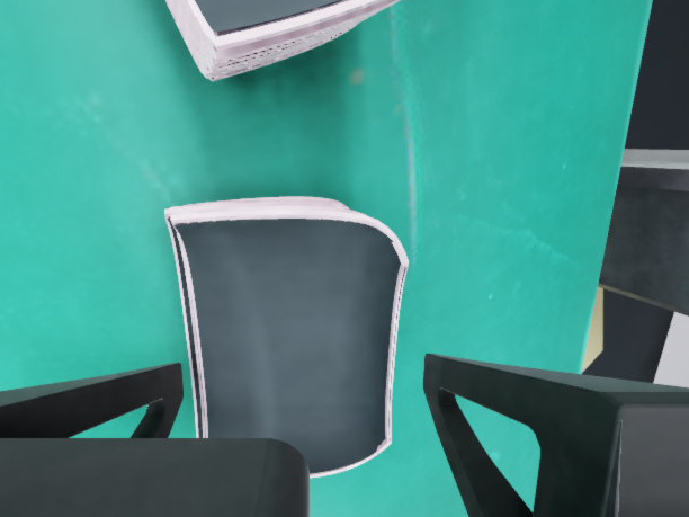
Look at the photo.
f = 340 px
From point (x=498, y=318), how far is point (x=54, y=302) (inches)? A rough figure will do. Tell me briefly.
Somewhere around 10 inches.
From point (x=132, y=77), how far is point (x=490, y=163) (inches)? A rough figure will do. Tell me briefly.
Somewhere around 7 inches.
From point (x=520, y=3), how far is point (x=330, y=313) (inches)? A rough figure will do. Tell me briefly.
Somewhere around 7 inches.
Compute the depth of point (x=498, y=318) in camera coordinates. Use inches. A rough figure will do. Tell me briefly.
9 inches or so.
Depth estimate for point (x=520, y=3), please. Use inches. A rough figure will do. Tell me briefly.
It's roughly 7 inches from the lens.
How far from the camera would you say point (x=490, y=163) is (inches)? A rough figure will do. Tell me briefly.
The depth is 8 inches.
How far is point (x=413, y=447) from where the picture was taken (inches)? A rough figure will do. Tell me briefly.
The depth is 9 inches.
